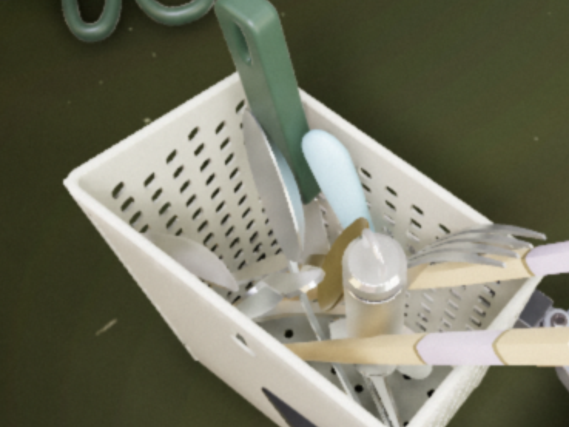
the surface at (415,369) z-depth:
17 inches
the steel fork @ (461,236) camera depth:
13 inches
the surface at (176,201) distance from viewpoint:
15 inches
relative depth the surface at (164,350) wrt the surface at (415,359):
6 inches
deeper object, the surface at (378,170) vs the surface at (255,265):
the surface at (255,265)
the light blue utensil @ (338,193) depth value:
15 inches
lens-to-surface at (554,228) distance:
19 inches
